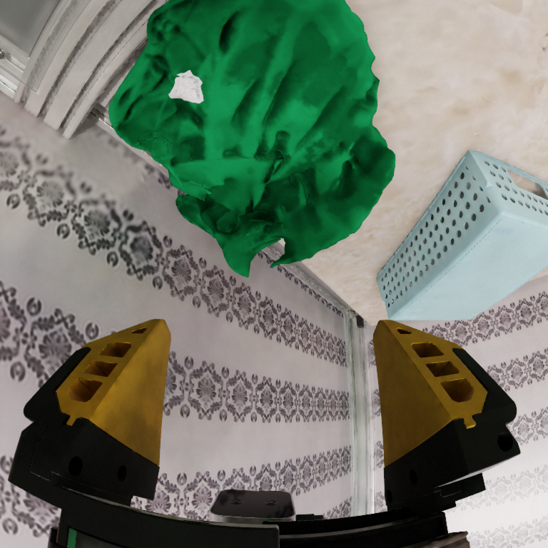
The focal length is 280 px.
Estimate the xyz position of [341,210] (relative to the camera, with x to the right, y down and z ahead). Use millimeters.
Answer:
(53, -50, 216)

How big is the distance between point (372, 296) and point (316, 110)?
0.43 m

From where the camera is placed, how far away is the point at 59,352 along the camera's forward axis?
0.608 ft

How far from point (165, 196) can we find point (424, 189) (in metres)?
0.32

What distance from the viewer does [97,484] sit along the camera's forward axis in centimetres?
5.3

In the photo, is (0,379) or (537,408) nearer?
(0,379)

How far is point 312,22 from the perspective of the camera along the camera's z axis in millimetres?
127

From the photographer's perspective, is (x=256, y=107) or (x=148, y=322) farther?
(x=256, y=107)

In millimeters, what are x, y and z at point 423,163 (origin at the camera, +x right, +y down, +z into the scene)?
(161, -119, 261)

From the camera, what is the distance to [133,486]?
2.82 inches

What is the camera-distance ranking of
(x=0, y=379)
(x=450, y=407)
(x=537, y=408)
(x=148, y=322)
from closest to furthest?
(x=450, y=407) < (x=148, y=322) < (x=0, y=379) < (x=537, y=408)

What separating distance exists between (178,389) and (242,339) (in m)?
0.13

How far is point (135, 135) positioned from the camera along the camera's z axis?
0.20 m

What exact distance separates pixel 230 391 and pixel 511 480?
64.6 cm

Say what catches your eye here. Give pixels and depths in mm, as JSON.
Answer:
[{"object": "light blue plastic basket", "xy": [497, 239], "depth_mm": 234}]

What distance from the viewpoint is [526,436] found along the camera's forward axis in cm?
37.0

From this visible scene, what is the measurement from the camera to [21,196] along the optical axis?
0.586ft

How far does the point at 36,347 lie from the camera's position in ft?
0.55
